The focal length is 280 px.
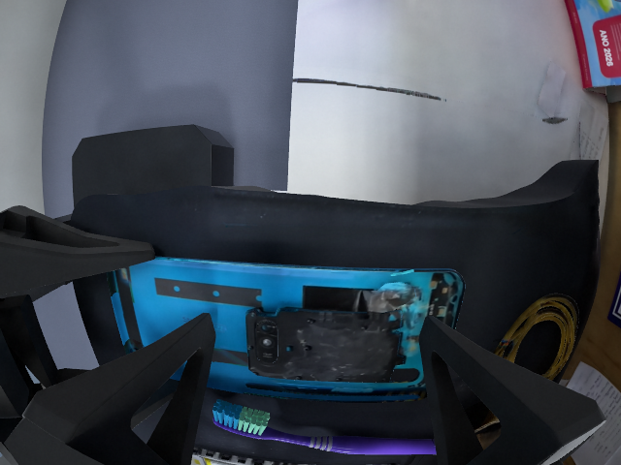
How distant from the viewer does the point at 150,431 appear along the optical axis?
0.481ft

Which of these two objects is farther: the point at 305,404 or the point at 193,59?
the point at 193,59

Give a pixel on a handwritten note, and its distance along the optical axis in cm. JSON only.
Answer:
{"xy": [598, 123], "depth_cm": 20.9}

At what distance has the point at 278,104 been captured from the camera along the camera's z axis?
3.038ft

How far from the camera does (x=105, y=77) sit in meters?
0.90

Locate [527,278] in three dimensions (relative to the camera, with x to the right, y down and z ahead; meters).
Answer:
(0.106, 0.023, 0.108)

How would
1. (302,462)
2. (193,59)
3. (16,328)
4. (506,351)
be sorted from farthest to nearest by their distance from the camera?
1. (193,59)
2. (302,462)
3. (506,351)
4. (16,328)

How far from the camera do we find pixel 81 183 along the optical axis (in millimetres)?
773

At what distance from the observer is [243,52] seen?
2.892 feet

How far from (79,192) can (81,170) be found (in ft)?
0.26

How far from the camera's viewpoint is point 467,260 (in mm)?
107

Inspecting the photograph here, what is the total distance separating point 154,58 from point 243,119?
511 mm

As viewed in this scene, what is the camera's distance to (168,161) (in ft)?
2.45

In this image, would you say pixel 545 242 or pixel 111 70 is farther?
pixel 111 70

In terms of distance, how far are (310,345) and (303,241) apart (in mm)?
46

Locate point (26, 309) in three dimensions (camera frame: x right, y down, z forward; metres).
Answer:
(-0.140, 0.038, 0.085)

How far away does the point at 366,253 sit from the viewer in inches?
4.27

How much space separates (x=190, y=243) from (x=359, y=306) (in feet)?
0.25
